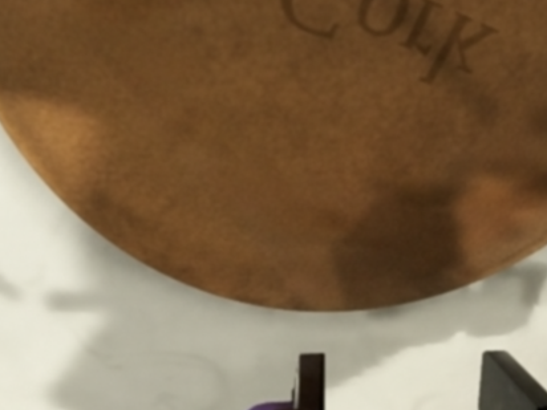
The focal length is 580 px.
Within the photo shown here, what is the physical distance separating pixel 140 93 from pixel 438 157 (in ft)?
0.26

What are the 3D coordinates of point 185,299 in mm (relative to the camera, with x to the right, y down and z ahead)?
(-28, 31, 189)

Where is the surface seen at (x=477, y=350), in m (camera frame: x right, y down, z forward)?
(0.081, 0.058, 0.218)

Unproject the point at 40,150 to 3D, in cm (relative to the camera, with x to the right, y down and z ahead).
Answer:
(-5.5, -1.2, 14.6)

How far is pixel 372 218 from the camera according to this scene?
0.17 metres

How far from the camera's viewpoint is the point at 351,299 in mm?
183

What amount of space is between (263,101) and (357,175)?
3.3 centimetres

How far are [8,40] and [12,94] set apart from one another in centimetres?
1.2

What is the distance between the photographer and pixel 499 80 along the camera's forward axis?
145 mm

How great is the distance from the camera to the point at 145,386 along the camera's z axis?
0.693 ft

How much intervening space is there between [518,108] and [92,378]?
0.17m

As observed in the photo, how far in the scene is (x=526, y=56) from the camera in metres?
0.14

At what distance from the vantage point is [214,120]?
145 millimetres

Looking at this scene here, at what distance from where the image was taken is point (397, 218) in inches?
6.56

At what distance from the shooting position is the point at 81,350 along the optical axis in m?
0.20

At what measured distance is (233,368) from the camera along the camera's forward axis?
0.21 metres
